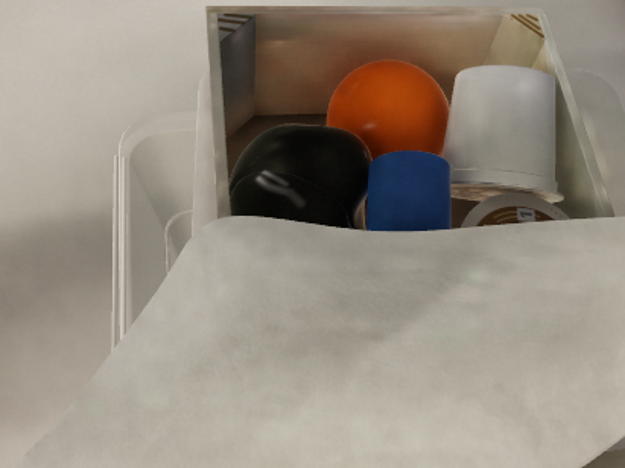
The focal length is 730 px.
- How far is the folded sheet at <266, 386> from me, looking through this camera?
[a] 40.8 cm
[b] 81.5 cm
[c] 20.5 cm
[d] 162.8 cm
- c
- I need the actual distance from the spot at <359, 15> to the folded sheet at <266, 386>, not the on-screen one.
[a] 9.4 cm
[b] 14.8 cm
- b
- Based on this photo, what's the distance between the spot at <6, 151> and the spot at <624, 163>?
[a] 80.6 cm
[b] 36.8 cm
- b
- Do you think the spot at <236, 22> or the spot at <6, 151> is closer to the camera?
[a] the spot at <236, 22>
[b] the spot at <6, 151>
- a
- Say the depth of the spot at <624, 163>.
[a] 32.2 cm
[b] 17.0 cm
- a
